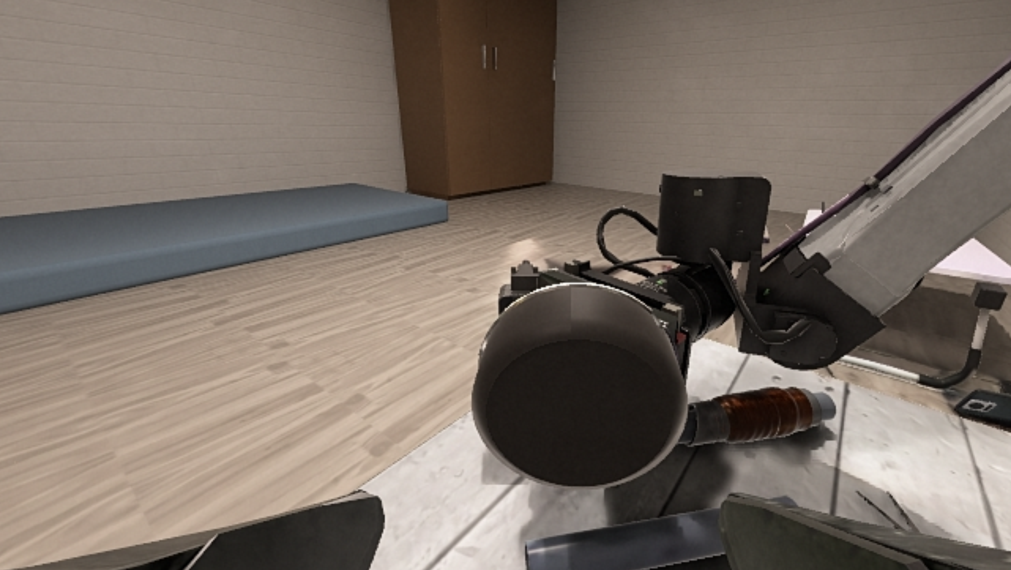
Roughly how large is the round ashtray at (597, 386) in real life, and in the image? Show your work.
Physical span ≈ 7.7 cm
Endpoints: (473, 386), (685, 386)
Span in pixels = 685 - 473 = 212 px
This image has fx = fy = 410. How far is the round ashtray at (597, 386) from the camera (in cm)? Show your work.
Distance = focal length * physical span / span in pixels = 410 * 7.7 / 212 = 14.9 cm
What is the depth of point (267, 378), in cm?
89.7
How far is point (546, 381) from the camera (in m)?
0.15
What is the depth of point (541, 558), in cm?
22.1
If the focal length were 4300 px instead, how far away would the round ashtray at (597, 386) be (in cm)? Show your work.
Distance = focal length * physical span / span in pixels = 4300 * 7.7 / 212 = 156.2 cm
